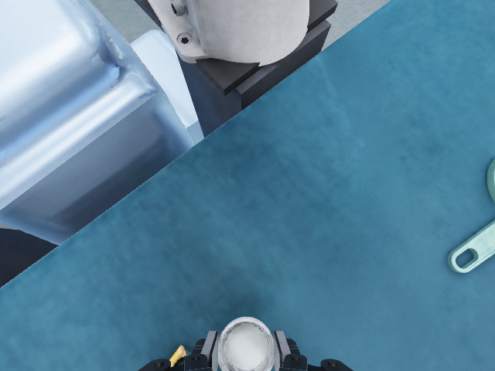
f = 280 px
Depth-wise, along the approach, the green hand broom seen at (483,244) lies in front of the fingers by 6.6 cm.
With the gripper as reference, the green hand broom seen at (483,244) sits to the right.
